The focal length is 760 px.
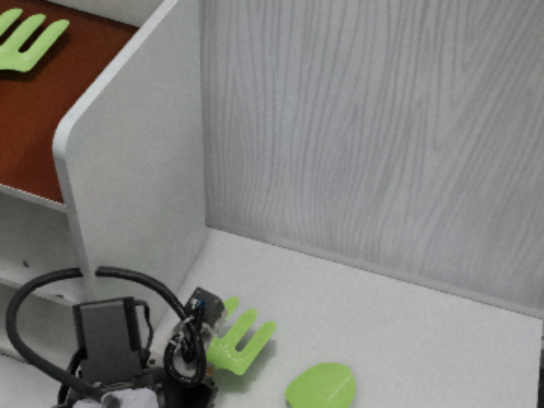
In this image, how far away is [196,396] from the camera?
0.76 meters

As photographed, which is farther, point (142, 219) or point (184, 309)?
point (142, 219)

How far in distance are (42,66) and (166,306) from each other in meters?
0.34

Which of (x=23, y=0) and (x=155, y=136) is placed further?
(x=23, y=0)

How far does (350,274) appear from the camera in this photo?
103.7 centimetres

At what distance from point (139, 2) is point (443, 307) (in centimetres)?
53.8

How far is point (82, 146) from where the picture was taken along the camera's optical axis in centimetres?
63.7

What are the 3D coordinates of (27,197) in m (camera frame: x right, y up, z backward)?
(-0.209, 0.004, -0.671)

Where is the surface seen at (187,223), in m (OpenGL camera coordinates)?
(-0.104, -0.026, -0.956)

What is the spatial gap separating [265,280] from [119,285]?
0.27m

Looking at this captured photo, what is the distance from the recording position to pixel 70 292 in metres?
0.78

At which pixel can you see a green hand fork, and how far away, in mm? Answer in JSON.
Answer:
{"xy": [219, 359], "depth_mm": 876}

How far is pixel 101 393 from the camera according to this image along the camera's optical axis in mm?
544

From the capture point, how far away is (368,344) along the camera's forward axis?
960 mm

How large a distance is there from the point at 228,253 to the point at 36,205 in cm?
28.4

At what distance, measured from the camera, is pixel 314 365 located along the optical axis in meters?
0.93

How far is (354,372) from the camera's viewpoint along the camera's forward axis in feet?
3.05
